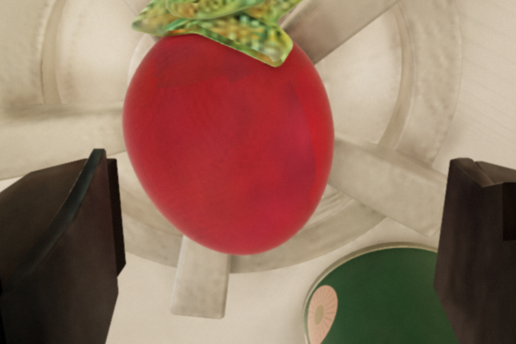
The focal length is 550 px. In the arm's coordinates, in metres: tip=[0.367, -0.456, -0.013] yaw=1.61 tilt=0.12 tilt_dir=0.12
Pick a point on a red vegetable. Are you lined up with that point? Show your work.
Red vegetable: pixel (205, 125)
Going straight down, the gripper lands at: (274, 159)
Error right in the image: about -0.014 m
Error up in the image: about 0.008 m
Image right, in the arm's axes = (cos(yaw), sin(yaw)) = (cos(1.61), sin(1.61)) = (-0.039, 0.999)
Image up, in the arm's axes = (-sin(yaw), cos(yaw)) = (-0.999, -0.039)
Move = error right * image right + error up * image up = -0.014 * (-0.039, 0.999) + 0.008 * (-0.999, -0.039) = (-0.007, -0.014) m
Goal = tip + move = (0.367, -0.456) + (-0.007, -0.014) = (0.360, -0.470) m
Length of the move = sqrt((-0.007)^2 + (-0.014)^2) = 0.016 m
Lined up (within 0.02 m)? 0.016 < 0.02, so yes
